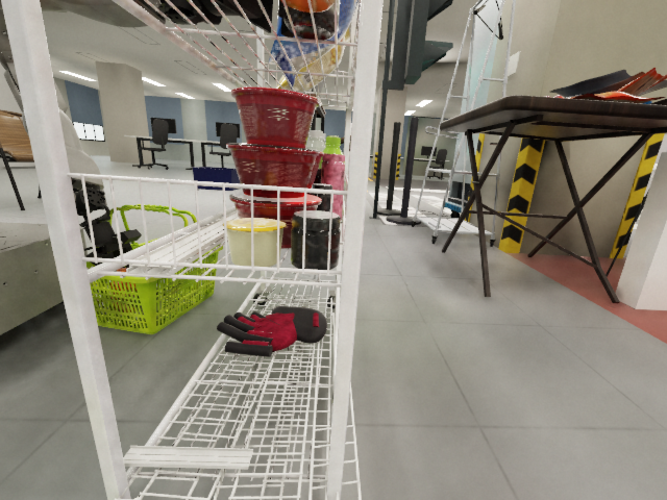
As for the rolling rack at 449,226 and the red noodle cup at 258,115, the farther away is the rolling rack.
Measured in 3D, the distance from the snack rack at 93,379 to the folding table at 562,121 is 1438 mm.
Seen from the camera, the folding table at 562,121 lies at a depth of 1056 mm.
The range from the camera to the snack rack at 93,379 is 316 mm.
